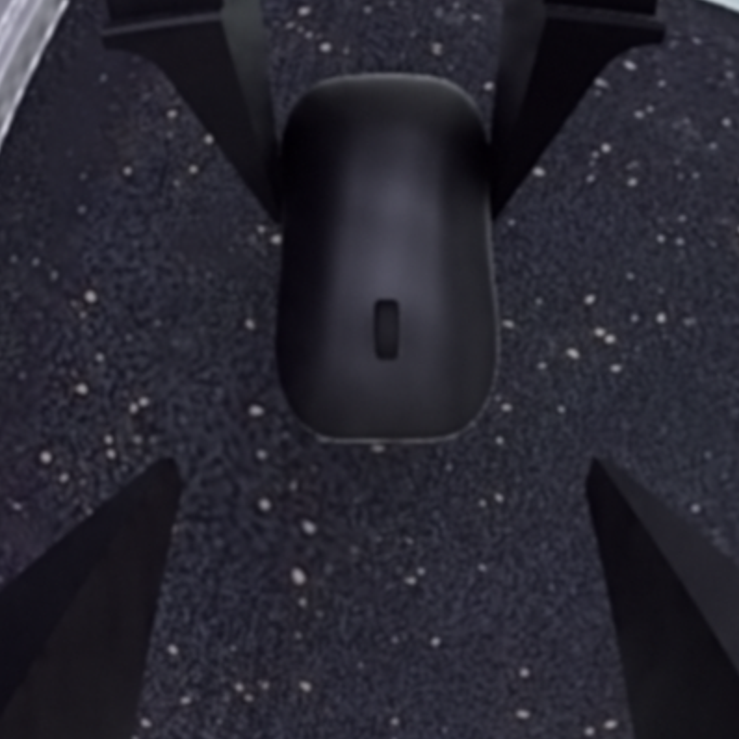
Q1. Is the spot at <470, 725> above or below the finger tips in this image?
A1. below

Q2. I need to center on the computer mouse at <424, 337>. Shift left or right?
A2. right

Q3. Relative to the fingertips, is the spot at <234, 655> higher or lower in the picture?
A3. lower

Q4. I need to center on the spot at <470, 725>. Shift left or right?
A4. right

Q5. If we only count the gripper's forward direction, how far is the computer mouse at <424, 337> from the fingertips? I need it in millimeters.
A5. 49 mm

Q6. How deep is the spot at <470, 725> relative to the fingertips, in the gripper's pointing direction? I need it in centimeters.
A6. 3.4 cm

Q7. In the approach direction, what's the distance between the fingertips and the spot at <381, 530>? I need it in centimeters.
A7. 11.3 cm

